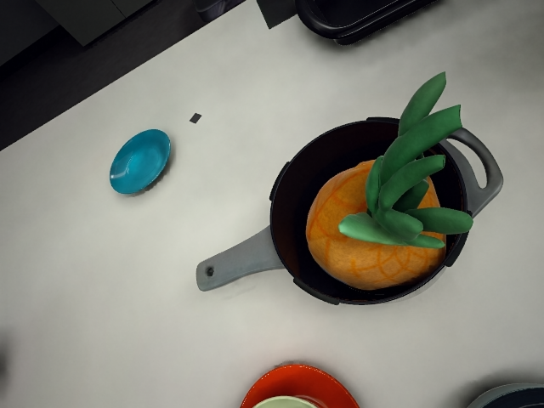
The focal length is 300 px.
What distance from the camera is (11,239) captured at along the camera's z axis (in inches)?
17.83

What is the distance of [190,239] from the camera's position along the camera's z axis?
32.6 cm

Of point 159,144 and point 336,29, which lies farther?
point 159,144

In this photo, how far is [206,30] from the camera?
0.498m

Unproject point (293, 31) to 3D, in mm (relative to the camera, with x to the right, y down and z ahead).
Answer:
(29, -234, 410)

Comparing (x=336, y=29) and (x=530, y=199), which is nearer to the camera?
(x=530, y=199)

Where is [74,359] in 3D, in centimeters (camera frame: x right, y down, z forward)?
(-20.7, 16.3, 31.7)

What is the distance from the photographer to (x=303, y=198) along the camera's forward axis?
0.240m

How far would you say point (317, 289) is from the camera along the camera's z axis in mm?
181

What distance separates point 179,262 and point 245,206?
0.090 metres

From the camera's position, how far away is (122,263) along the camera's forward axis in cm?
34.8

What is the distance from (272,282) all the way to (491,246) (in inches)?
6.78

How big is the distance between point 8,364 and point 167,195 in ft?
0.867

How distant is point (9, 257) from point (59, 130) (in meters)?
0.233

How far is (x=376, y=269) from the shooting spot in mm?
164

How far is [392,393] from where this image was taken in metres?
0.205

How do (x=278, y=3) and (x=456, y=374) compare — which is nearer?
(x=456, y=374)
